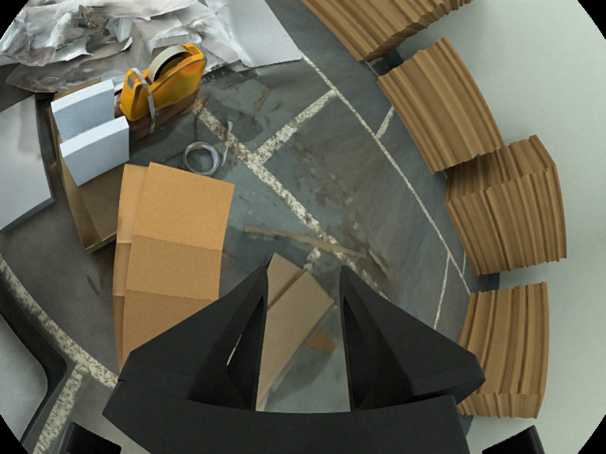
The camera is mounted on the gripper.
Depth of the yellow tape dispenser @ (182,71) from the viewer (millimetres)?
Approx. 397 mm.
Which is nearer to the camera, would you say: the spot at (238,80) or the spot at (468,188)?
The spot at (238,80).
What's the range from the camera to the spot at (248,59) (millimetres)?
Approx. 702 mm.
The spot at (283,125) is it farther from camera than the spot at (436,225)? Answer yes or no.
No.
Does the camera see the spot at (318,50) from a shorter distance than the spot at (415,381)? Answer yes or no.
No.
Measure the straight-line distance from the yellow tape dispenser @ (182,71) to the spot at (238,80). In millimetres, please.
Approx. 319 mm.
